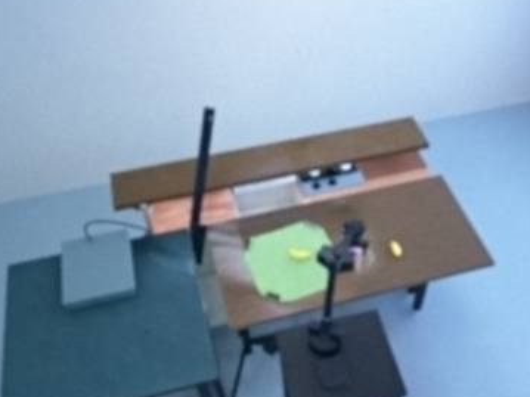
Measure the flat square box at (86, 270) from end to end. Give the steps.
Actual span ≈ 22.4 cm
Endpoints: (62, 276), (131, 262)
Apparent span = sqrt((131 - 62)^2 + (276 - 262)^2) = 70 px
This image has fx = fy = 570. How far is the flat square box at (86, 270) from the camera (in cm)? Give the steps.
Distance from the camera = focal length * actual span / apparent span = 570 * 22.4 / 70 = 182.4 cm
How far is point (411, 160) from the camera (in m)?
2.36
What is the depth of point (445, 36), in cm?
316.8
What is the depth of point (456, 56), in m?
3.30
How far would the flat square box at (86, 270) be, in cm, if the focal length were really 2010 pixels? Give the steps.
Distance from the camera = focal length * actual span / apparent span = 2010 * 22.4 / 70 = 643.2 cm
